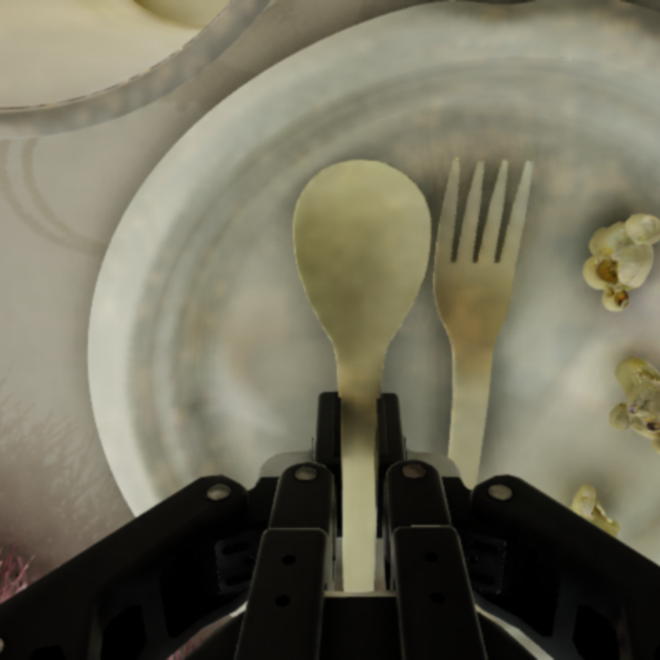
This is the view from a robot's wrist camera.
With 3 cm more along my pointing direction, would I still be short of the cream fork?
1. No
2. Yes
1
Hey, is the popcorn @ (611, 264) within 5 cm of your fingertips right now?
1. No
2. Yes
1
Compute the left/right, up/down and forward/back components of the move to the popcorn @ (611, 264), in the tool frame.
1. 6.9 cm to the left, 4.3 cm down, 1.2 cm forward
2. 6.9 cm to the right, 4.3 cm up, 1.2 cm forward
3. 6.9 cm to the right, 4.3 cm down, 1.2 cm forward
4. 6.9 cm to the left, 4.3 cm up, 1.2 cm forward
2
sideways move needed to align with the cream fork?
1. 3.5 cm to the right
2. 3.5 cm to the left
1
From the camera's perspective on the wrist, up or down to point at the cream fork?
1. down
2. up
2
